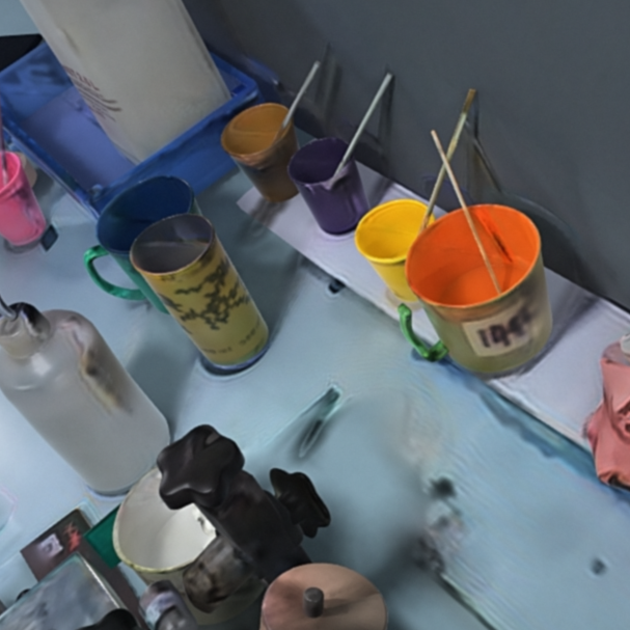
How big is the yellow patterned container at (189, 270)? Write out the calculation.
Real span ≈ 13.3 cm
Edge pixels: (155, 223), (257, 353)
Apparent span = sqrt((257 - 155)^2 + (353 - 223)^2) = 165 px
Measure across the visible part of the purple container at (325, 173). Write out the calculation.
Real span ≈ 8.4 cm
Edge pixels: (310, 142), (353, 229)
Apparent span = sqrt((353 - 310)^2 + (229 - 142)^2) = 97 px
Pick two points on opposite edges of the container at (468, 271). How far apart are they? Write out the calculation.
Real span ≈ 12.3 cm
Edge pixels: (459, 208), (483, 372)
Apparent span = sqrt((483 - 459)^2 + (372 - 208)^2) = 166 px
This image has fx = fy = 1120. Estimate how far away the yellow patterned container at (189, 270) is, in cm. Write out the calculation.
Distance = focal length * real span / apparent span = 1120 * 13.3 / 165 = 90.3 cm
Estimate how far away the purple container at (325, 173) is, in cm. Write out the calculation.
Distance = focal length * real span / apparent span = 1120 * 8.4 / 97 = 97.0 cm
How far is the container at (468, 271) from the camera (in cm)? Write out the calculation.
Distance = focal length * real span / apparent span = 1120 * 12.3 / 166 = 83.0 cm
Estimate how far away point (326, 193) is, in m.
0.94
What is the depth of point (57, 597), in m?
0.66
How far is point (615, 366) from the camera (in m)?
0.76
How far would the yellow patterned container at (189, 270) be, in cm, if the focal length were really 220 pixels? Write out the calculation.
Distance = focal length * real span / apparent span = 220 * 13.3 / 165 = 17.7 cm
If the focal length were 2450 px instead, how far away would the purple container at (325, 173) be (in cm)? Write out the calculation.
Distance = focal length * real span / apparent span = 2450 * 8.4 / 97 = 212.2 cm
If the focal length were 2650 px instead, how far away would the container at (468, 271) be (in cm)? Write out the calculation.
Distance = focal length * real span / apparent span = 2650 * 12.3 / 166 = 196.4 cm
